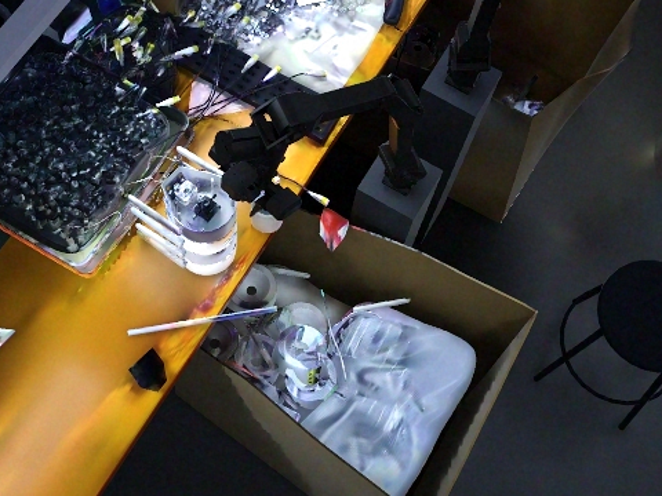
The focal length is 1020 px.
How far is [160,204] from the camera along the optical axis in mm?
2151

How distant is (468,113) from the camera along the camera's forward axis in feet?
7.550

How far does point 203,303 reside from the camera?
6.812 ft

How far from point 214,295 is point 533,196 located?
4.426ft

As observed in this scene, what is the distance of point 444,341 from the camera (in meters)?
2.345

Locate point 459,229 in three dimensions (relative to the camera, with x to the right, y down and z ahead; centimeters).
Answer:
(38.5, -5.6, 303.6)

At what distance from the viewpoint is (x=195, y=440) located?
273.7 cm

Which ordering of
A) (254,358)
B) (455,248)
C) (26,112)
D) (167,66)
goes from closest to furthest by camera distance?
(26,112) → (167,66) → (254,358) → (455,248)

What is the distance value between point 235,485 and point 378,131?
1061mm

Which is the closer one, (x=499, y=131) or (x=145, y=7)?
(x=145, y=7)

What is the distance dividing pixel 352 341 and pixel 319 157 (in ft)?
1.472

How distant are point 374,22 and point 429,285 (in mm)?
627

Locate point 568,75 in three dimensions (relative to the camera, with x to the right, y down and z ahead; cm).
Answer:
(75.6, -55.0, 322.9)

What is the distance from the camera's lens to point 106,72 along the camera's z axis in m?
2.166

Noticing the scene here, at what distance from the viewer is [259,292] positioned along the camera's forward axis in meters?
2.498

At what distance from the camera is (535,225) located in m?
3.062

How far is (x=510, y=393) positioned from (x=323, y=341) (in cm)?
71.8

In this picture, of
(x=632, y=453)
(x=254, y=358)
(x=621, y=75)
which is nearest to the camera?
(x=254, y=358)

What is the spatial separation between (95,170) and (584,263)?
1.570 metres

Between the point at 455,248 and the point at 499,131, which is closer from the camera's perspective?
the point at 499,131

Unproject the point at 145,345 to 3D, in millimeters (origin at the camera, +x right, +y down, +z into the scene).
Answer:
(-369, 193, 2034)

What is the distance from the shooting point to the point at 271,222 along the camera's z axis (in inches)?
82.24

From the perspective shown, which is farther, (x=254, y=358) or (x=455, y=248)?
(x=455, y=248)
